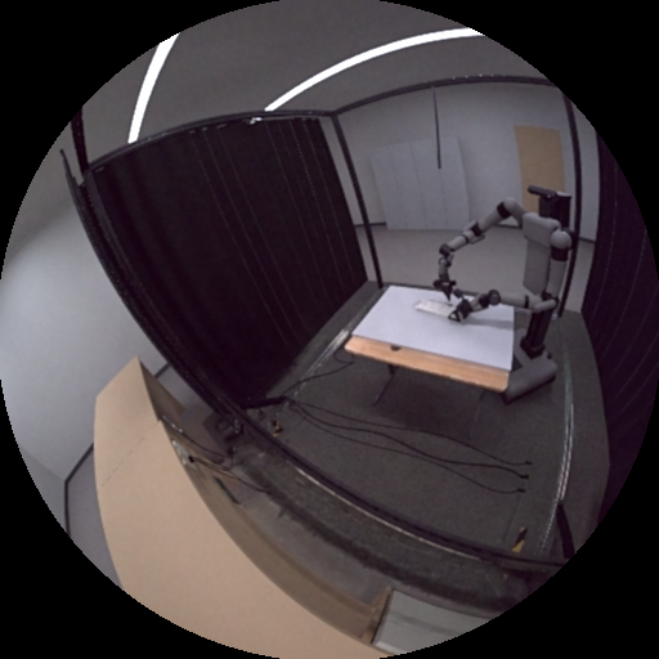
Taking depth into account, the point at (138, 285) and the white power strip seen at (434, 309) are 1.52 m apart.
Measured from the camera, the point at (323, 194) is 2.01 m away.
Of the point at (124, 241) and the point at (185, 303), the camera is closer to the point at (124, 241).
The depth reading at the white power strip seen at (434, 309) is 1.12 m.
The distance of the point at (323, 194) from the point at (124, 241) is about 1.80 m.
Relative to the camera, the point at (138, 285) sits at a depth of 0.83 m.
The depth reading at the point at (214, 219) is 1.27 m.
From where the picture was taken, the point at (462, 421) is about 1.18 m away.
